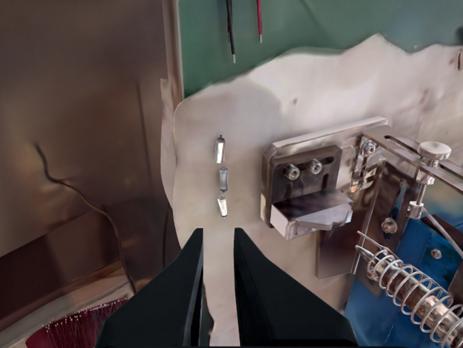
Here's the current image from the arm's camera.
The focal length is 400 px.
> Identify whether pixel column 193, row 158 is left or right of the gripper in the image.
left
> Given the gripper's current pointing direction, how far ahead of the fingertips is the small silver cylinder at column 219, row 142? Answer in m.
0.074 meters
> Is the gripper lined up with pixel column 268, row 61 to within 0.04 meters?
no
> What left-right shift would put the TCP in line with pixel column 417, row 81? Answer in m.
0.135 meters right
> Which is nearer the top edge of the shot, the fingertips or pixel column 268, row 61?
pixel column 268, row 61
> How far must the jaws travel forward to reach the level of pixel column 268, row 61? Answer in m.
0.089 meters
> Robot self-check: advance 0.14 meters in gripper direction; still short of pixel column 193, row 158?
no
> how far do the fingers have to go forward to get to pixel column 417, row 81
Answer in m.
0.135 meters
